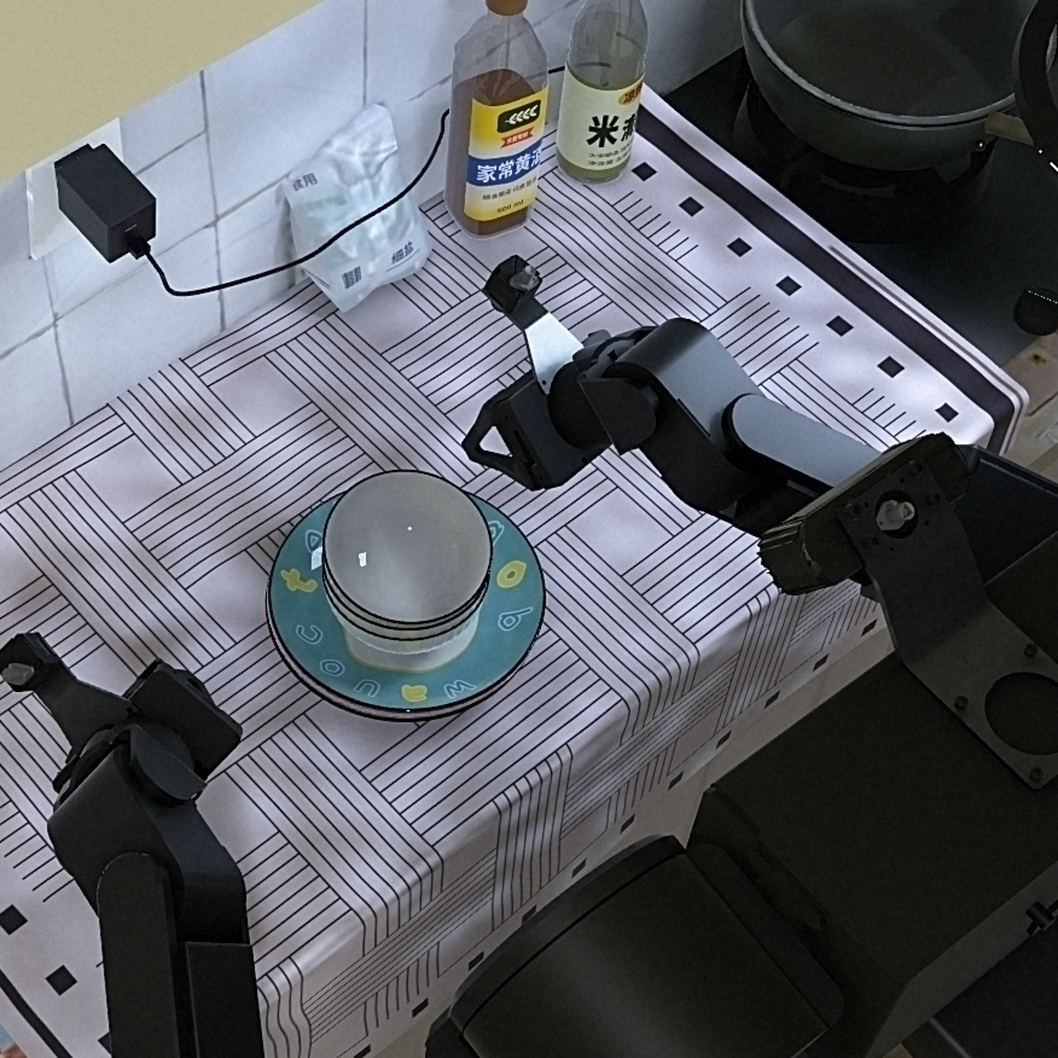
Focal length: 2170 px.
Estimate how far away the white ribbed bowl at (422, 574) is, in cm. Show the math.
True span ≈ 11.7 cm
Edges: (322, 548), (492, 548)
Span in pixels = 492 - 322 = 170 px
Depth = focal length * true span / span in pixels = 2170 * 11.7 / 170 = 149.3 cm
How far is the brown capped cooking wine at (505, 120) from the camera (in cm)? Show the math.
True span ≈ 7.6 cm
Edges: (449, 116), (544, 123)
Span in pixels = sqrt((544 - 449)^2 + (123 - 116)^2) = 95 px
Depth = focal length * true span / span in pixels = 2170 * 7.6 / 95 = 173.6 cm
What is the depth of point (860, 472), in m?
0.936
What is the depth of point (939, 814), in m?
0.883
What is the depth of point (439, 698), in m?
1.500
